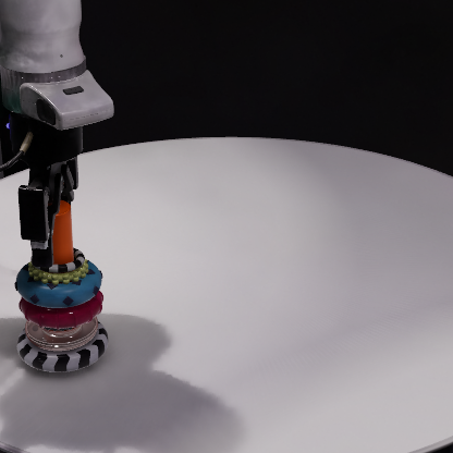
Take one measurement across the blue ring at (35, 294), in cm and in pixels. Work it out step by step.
Actual size ≈ 9.6 cm
Opposite edges: (15, 287), (101, 282)
Size in the image = √((101 − 15)² + (287 − 282)²) = 86 px
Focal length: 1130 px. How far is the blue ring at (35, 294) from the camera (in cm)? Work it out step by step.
Depth = focal length × actual size ÷ size in the image = 1130 × 9.6 ÷ 86 = 126.1 cm
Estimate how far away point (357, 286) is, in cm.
146.9
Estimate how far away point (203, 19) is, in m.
2.702
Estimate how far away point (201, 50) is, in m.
2.738
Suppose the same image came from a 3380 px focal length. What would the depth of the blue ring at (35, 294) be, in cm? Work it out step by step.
Depth = focal length × actual size ÷ size in the image = 3380 × 9.6 ÷ 86 = 377.3 cm
